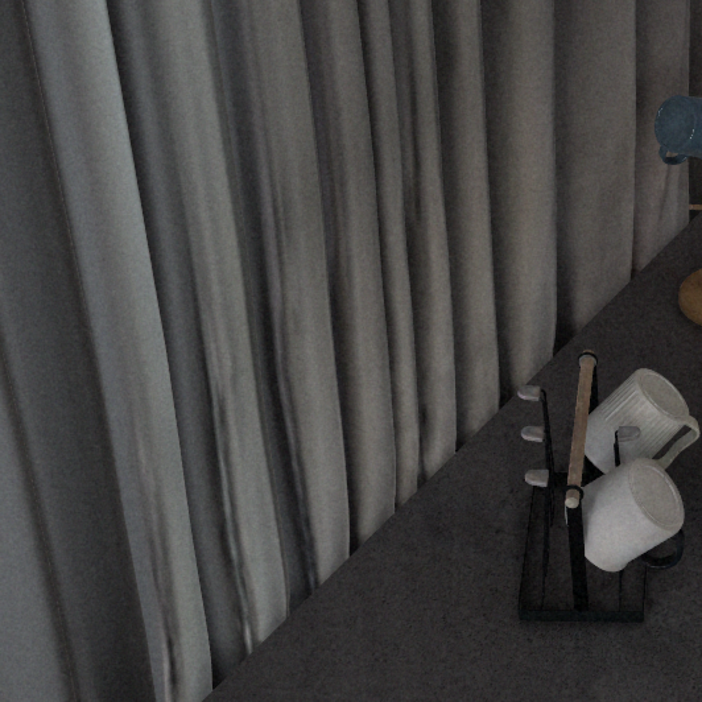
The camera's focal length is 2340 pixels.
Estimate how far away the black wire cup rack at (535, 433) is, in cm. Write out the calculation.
Actual span ≈ 28.5 cm
Edge pixels: (582, 352), (582, 621)
Apparent span = 621 - 352 = 269 px
Distance = focal length · actual span / apparent span = 2340 · 28.5 / 269 = 247.9 cm
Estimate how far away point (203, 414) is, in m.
2.252
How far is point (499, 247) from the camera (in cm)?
264.7
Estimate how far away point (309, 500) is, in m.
2.424
